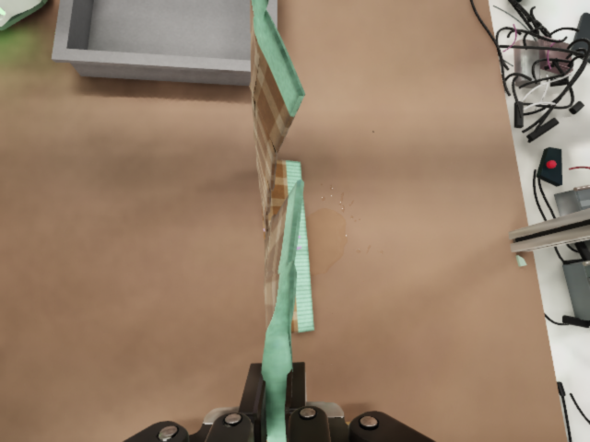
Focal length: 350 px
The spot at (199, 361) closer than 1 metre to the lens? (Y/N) Y
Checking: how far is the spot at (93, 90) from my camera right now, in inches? 26.1 inches
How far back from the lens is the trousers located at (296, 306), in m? 0.610 metres
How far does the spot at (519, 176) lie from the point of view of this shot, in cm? 72.1 centimetres
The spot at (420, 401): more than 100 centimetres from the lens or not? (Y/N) N
